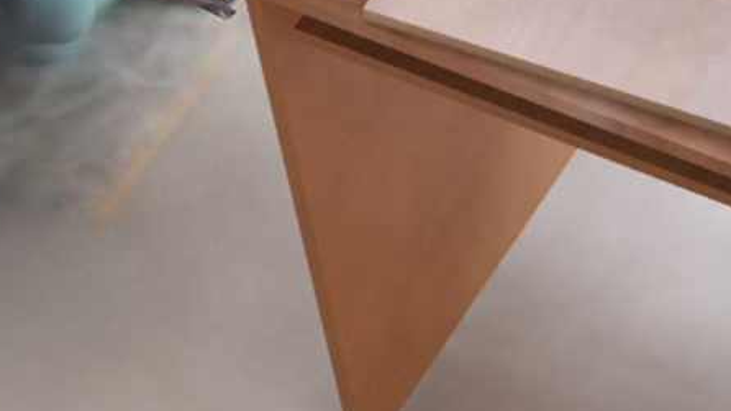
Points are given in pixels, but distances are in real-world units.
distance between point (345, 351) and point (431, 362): 21 centimeters
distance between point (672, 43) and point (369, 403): 74 centimeters
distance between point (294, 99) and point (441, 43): 26 centimeters
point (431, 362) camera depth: 281 centimeters
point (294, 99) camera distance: 234 centimeters
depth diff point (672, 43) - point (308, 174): -35 centimeters
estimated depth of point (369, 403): 271 centimeters
